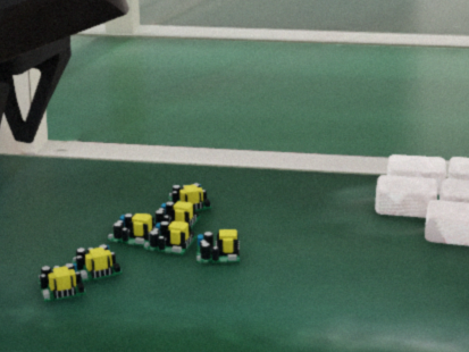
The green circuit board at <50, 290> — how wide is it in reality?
about 3.2 cm
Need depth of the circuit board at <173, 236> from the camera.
about 82.1 cm
